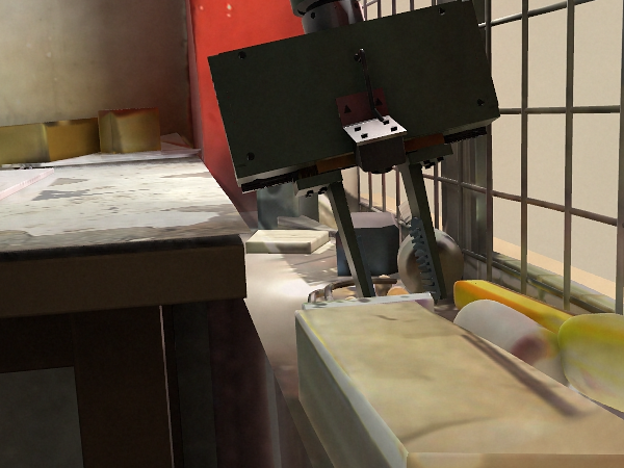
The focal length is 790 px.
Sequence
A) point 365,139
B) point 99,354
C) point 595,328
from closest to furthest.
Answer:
point 595,328
point 365,139
point 99,354

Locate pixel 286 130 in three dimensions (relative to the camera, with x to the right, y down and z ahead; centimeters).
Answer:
(-1.4, -5.7, 43.6)

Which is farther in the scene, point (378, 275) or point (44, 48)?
point (44, 48)

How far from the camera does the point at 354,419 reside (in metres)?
0.25

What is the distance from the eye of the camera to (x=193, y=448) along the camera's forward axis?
4.630ft

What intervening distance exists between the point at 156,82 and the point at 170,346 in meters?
0.43

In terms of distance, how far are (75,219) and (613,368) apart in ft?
1.12

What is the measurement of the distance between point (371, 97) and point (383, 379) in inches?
8.50

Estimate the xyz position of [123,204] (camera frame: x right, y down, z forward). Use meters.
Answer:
(-0.139, -0.022, 0.582)

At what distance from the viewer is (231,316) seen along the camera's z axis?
27.77 inches

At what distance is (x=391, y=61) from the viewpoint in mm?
443

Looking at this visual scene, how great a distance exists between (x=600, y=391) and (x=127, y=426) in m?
0.34

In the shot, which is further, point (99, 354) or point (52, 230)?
point (99, 354)

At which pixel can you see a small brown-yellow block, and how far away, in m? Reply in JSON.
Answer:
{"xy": [138, 132], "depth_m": 1.096}

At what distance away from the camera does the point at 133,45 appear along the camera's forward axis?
4.235 feet

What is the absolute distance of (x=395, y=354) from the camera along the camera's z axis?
282 mm

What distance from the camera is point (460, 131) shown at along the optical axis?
0.47m

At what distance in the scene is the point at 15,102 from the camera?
1270 millimetres

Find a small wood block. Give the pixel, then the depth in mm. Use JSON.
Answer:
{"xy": [305, 242], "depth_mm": 709}
